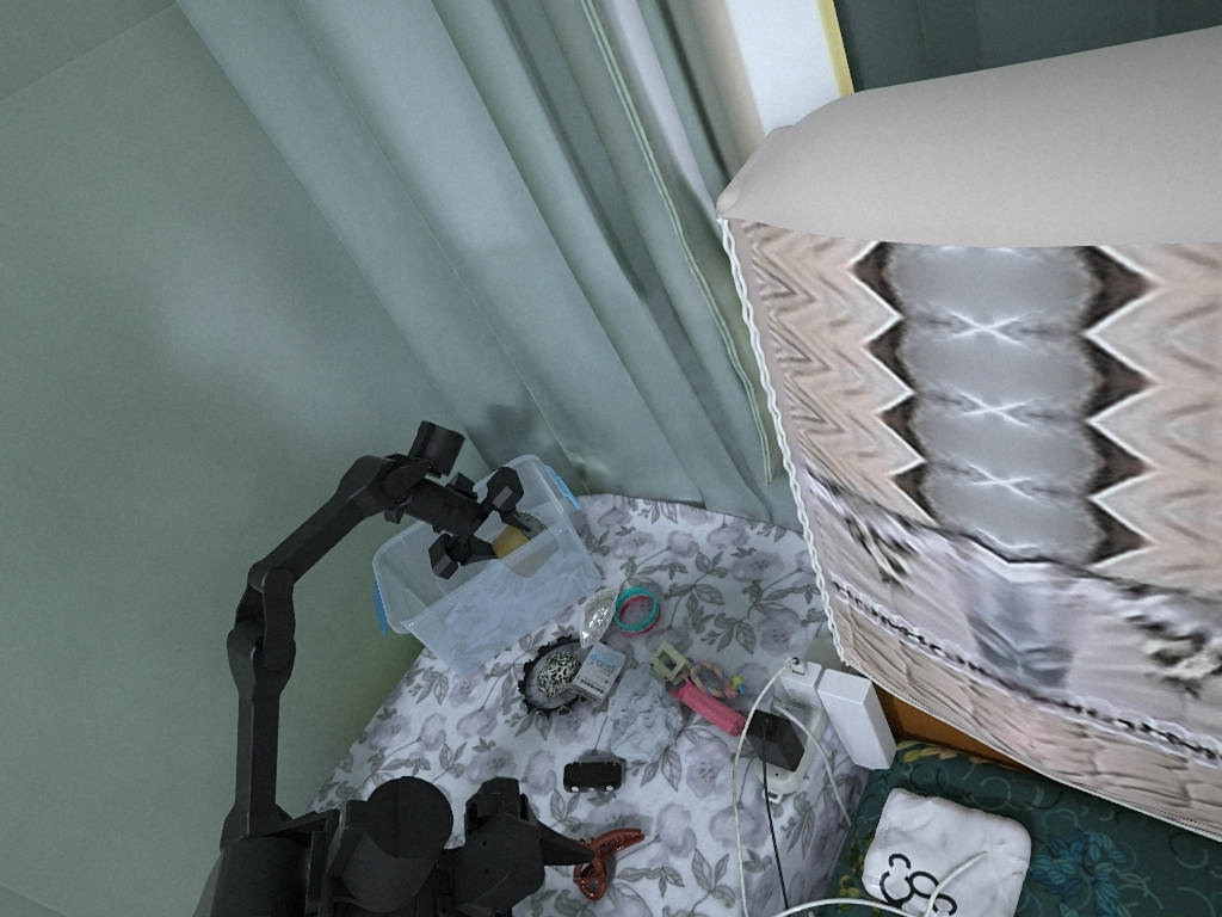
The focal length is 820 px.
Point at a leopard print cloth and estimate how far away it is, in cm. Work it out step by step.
Position in the image: (556, 675)
Opposite edges: (545, 695), (570, 652)
Apparent span = √((570 - 545)² + (695 - 652)²) = 50 px
Physical span ≈ 7.1 cm
Depth = focal length × physical span / apparent span = 820 × 7.1 / 50 = 116.4 cm
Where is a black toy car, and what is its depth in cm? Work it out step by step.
Position in the image: (573, 781)
Opposite edges: (563, 776), (621, 776)
Apparent span = 621 - 563 = 58 px
Physical span ≈ 7.2 cm
Depth = focal length × physical span / apparent span = 820 × 7.2 / 58 = 101.8 cm
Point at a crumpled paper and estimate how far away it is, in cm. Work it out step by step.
Position in the image: (643, 703)
Opposite edges: (620, 758), (663, 682)
Apparent span = √((663 - 620)² + (758 - 682)²) = 87 px
Physical span ≈ 10.6 cm
Depth = focal length × physical span / apparent span = 820 × 10.6 / 87 = 99.9 cm
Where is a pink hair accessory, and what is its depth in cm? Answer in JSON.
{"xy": [693, 696], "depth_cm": 104.0}
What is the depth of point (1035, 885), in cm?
82.4
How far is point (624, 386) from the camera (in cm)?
117.0
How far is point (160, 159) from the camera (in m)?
1.054
